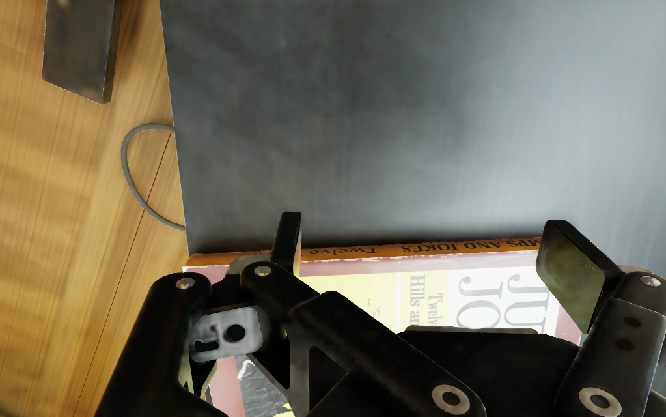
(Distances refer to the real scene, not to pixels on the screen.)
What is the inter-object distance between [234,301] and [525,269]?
13.6cm

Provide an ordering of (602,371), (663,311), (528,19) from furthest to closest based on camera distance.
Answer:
(528,19) > (663,311) > (602,371)

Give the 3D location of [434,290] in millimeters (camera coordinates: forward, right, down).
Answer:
(198, 45, 37)

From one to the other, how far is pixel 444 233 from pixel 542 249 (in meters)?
0.052

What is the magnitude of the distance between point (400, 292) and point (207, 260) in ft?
0.288

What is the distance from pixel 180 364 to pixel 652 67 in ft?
0.651

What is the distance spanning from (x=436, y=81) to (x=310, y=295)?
11.3cm

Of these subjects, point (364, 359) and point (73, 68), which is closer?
point (364, 359)

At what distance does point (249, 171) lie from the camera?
0.193 meters

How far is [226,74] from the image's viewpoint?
17.7 cm

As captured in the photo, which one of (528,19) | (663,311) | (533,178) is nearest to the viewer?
(663,311)

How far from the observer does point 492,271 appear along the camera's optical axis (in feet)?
0.635

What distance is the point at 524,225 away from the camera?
0.202 meters

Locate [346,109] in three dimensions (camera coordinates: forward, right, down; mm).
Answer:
(182, 5, -41)

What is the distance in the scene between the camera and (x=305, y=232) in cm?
20.5

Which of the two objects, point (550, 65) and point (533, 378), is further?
point (550, 65)

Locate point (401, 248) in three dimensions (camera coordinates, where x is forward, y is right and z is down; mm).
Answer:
(199, 31, 18)

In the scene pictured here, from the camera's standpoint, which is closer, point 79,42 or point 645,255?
point 645,255

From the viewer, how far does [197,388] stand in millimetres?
107

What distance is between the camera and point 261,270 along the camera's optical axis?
11.2 cm

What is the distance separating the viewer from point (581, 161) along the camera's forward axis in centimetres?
19.0

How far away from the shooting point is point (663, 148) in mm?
187

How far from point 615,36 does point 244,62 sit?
0.144 meters
